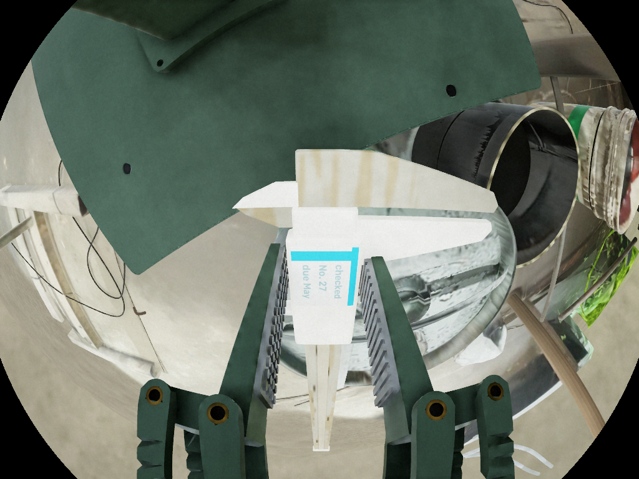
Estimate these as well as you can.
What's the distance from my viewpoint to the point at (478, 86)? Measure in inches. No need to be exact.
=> Roughly 6 in.
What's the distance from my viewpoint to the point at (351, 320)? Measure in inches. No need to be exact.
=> Roughly 4 in.
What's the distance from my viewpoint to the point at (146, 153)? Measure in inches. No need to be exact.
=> Roughly 6 in.
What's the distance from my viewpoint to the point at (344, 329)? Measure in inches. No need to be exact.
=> Roughly 5 in.
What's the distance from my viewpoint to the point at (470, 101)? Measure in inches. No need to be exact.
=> Roughly 6 in.
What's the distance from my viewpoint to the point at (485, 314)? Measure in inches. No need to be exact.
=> Roughly 9 in.
